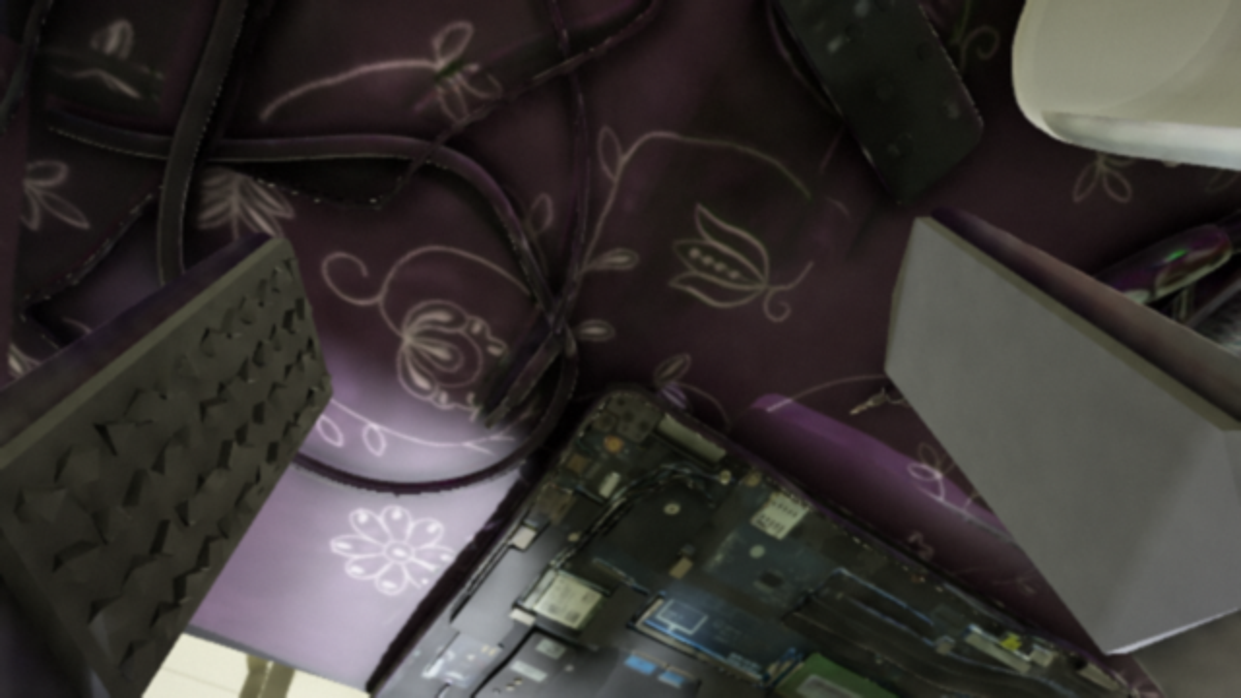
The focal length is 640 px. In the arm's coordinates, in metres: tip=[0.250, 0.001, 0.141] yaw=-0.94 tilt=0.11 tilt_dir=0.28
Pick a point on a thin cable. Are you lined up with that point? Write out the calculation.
Thin cable: at (512, 400)
Where the gripper would land: (585, 177)
Error right in the picture ≈ -0.030 m
Error up in the picture ≈ -0.077 m
Picture right, in the arm's axes = (cos(yaw), sin(yaw)) = (cos(-0.94), sin(-0.94)) = (0.590, -0.808)
Picture up, in the arm's axes = (-sin(yaw), cos(yaw)) = (0.808, 0.590)
Move = error right * picture right + error up * picture up = -0.030 * (0.590, -0.808) + (-0.077) * (0.808, 0.590) = (-0.080, -0.021) m
Goal = tip + move = (0.250, 0.001) + (-0.080, -0.021) = (0.170, -0.020) m
Length of the move = sqrt((-0.080)^2 + (-0.021)^2) = 0.083 m
Lined up (within 0.02 m)? 0.083 >= 0.02, so no
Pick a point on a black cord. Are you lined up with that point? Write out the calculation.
Black cord: at (163, 148)
Where the gripper would land: (585, 177)
Error right in the picture ≈ -0.126 m
Error up in the picture ≈ 0.013 m
Picture right, in the arm's axes = (cos(yaw), sin(yaw)) = (cos(-0.94), sin(-0.94)) = (0.590, -0.808)
Picture up, in the arm's axes = (-sin(yaw), cos(yaw)) = (0.808, 0.590)
Move = error right * picture right + error up * picture up = -0.126 * (0.590, -0.808) + 0.013 * (0.808, 0.590) = (-0.064, 0.109) m
Goal = tip + move = (0.250, 0.001) + (-0.064, 0.109) = (0.186, 0.110) m
Length of the move = sqrt((-0.064)^2 + 0.109^2) = 0.126 m
Lined up (within 0.02 m)? 0.126 >= 0.02, so no
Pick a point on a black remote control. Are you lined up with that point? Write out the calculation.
Black remote control: at (912, 94)
Where the gripper would land: (585, 177)
Error right in the picture ≈ 0.103 m
Error up in the picture ≈ 0.022 m
Picture right, in the arm's axes = (cos(yaw), sin(yaw)) = (cos(-0.94), sin(-0.94)) = (0.590, -0.808)
Picture up, in the arm's axes = (-sin(yaw), cos(yaw)) = (0.808, 0.590)
Move = error right * picture right + error up * picture up = 0.103 * (0.590, -0.808) + 0.022 * (0.808, 0.590) = (0.079, -0.070) m
Goal = tip + move = (0.250, 0.001) + (0.079, -0.070) = (0.329, -0.069) m
Length of the move = sqrt(0.079^2 + (-0.070)^2) = 0.106 m
Lined up (within 0.02 m)? 0.106 >= 0.02, so no
